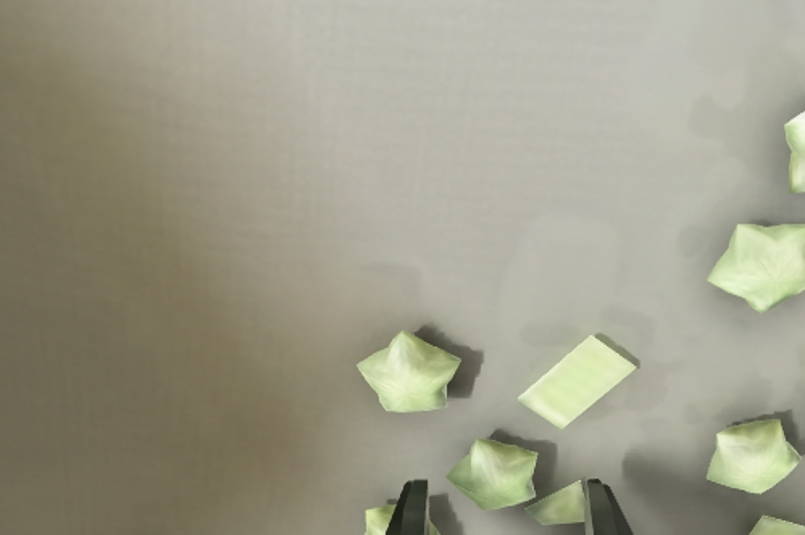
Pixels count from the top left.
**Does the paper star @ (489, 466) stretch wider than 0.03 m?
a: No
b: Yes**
a

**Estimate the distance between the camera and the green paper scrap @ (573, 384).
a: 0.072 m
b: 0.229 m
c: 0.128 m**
c

